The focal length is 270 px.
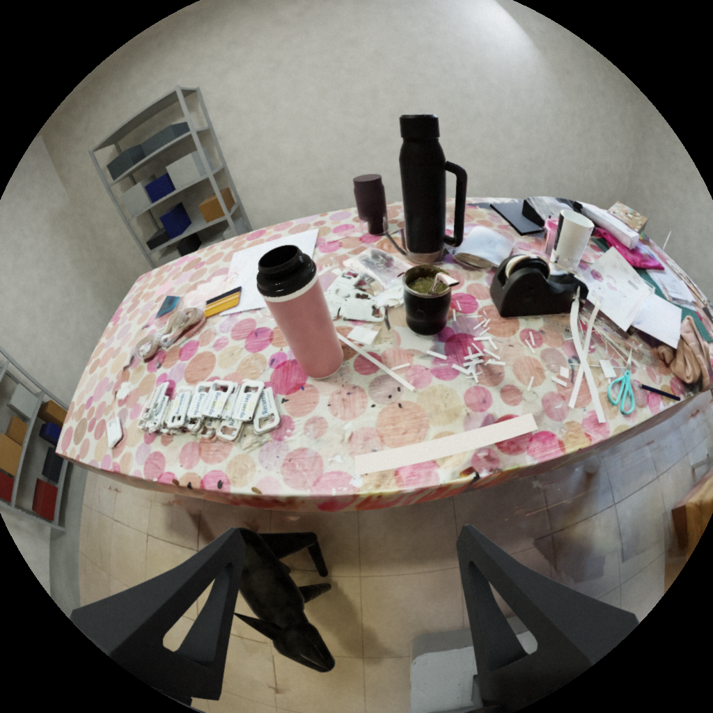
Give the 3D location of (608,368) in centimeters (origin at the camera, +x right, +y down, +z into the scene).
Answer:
(45.3, 2.2, 33.0)

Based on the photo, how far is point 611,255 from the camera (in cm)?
45.4

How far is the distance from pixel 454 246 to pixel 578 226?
285mm

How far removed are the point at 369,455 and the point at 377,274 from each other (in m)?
0.357

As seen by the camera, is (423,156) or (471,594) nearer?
(471,594)

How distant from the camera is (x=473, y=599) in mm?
62

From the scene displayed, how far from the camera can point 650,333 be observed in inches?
12.26

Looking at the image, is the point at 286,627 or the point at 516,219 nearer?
the point at 286,627

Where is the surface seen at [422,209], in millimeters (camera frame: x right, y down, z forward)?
(130, -289, 461)

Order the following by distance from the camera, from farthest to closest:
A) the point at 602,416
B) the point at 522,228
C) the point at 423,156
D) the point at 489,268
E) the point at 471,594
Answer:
the point at 522,228 > the point at 489,268 > the point at 423,156 > the point at 602,416 > the point at 471,594

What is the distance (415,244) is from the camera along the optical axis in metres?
0.536

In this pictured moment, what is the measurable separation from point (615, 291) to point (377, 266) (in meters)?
0.593

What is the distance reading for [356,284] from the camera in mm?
539

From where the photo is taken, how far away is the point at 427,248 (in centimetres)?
53.3

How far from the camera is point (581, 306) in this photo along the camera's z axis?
40.1 centimetres

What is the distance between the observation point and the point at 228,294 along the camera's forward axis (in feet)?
2.028

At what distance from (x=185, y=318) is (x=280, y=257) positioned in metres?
0.415
